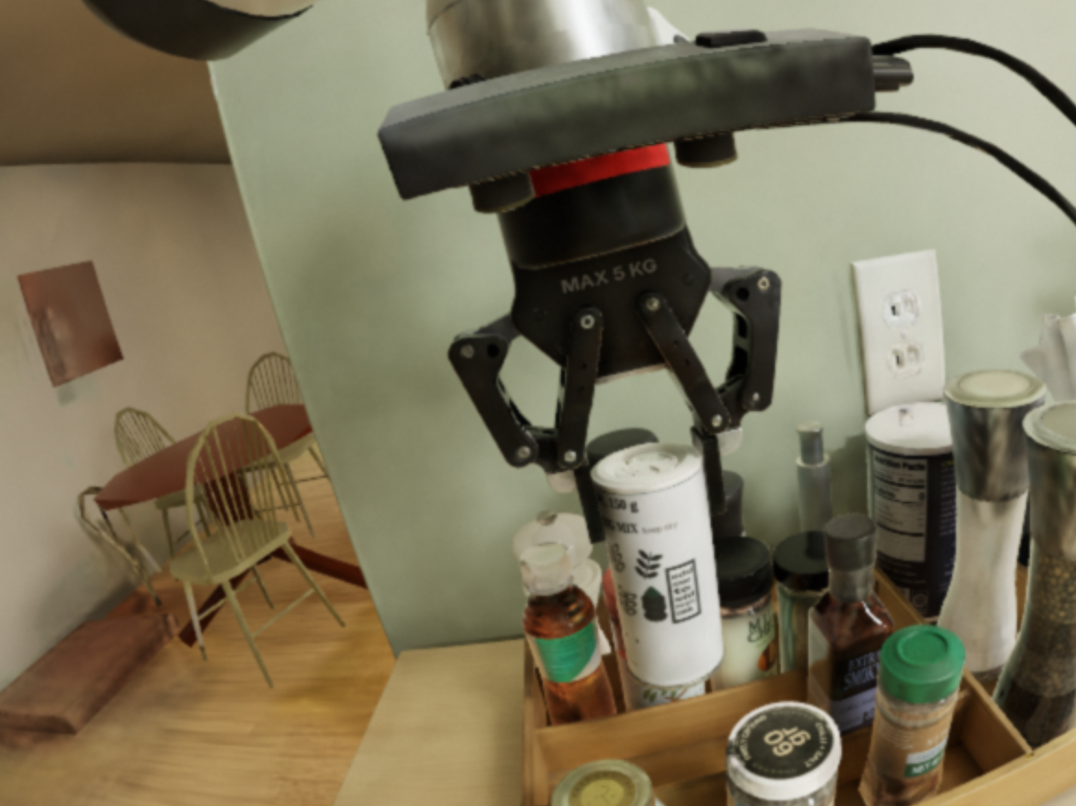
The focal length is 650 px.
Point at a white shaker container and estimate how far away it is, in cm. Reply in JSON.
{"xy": [665, 559], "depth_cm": 26.4}
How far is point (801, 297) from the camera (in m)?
0.425
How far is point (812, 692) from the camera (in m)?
0.321
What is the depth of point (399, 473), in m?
0.523
